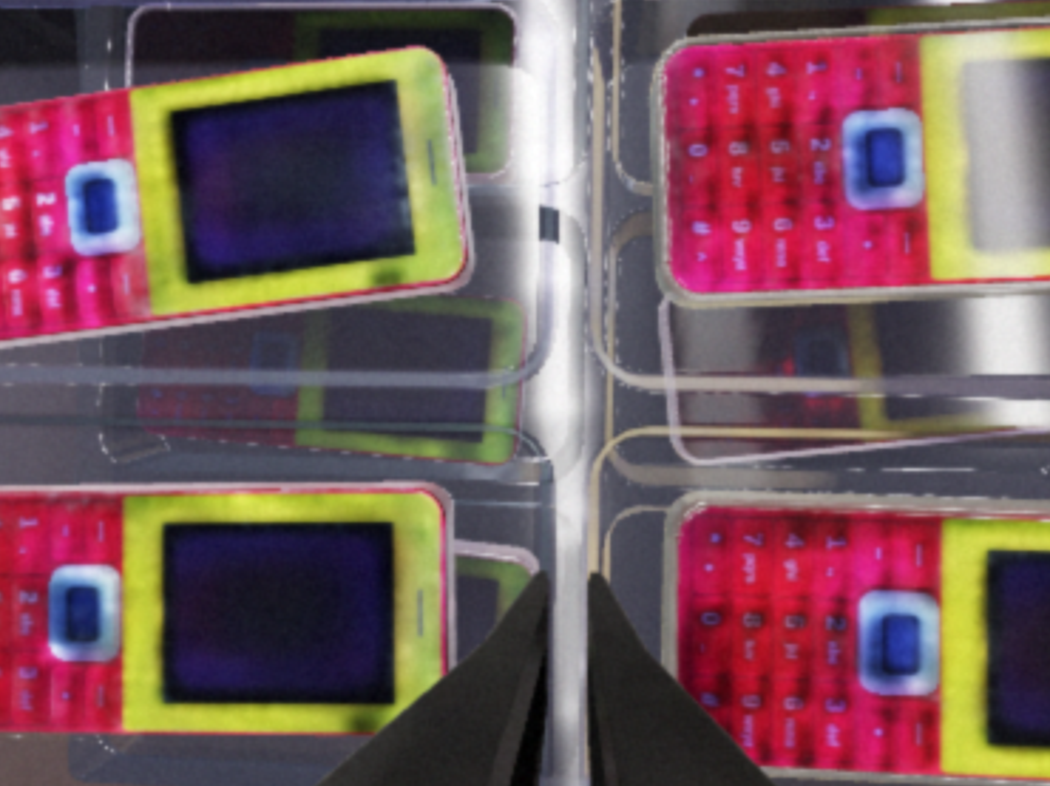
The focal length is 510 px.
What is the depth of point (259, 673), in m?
0.11
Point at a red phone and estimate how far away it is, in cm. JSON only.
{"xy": [4, 628], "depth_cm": 10.9}
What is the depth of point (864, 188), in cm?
10.2
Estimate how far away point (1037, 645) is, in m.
0.10
